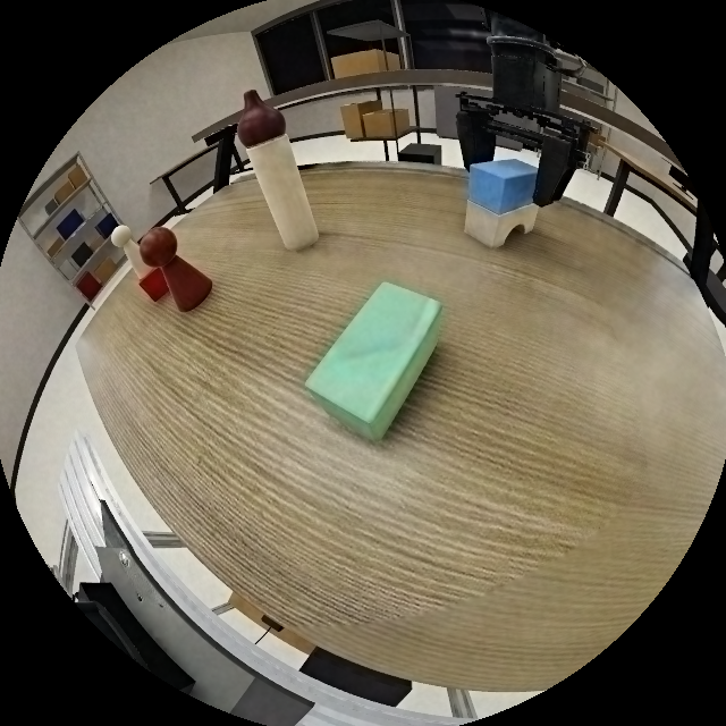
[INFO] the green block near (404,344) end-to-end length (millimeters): 60
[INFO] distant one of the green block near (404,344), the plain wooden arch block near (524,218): plain wooden arch block
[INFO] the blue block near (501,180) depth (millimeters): 112
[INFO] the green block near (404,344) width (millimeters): 37
